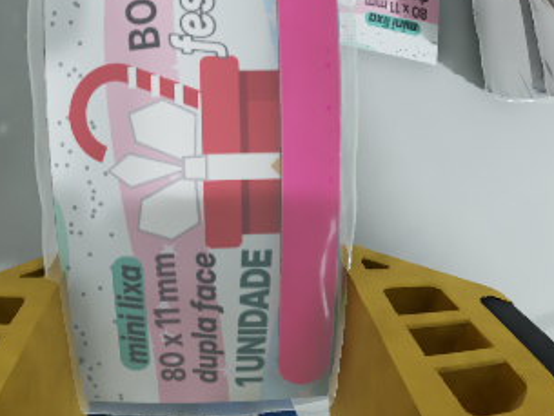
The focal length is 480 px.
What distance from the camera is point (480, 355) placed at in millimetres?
59

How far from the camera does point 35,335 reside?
61 millimetres

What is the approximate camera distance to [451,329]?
68mm

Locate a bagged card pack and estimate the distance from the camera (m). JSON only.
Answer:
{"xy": [155, 200], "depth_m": 0.074}

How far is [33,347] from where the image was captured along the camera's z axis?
60 millimetres

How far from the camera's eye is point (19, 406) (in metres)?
0.052

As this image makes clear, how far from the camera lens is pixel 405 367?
0.057 meters
